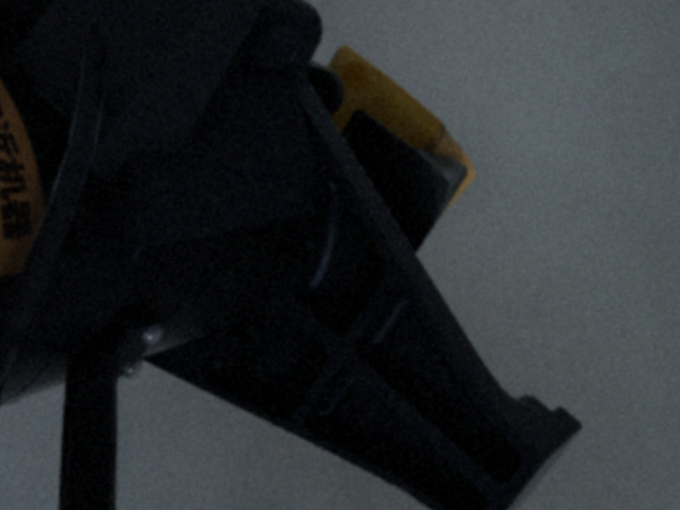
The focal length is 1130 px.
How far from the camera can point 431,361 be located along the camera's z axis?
0.186 metres

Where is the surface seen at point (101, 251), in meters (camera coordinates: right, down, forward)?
(-0.031, -0.001, 0.149)

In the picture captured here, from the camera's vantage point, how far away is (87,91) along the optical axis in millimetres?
138

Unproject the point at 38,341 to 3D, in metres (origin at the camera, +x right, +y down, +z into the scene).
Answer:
(-0.039, 0.011, 0.146)

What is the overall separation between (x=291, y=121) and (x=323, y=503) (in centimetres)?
14.7

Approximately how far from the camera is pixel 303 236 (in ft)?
0.628

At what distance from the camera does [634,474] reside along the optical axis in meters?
0.301

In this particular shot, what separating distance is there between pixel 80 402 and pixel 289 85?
0.213 ft

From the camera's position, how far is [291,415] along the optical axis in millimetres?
198

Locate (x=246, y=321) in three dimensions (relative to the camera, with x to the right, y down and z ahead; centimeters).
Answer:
(-1.6, 1.2, 20.0)

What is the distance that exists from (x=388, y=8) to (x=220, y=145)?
21.9cm

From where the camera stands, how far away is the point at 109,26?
142mm

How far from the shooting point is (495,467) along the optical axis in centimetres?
18.1

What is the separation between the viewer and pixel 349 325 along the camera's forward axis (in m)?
0.191

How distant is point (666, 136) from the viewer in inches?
13.56

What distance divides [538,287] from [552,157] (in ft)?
0.142
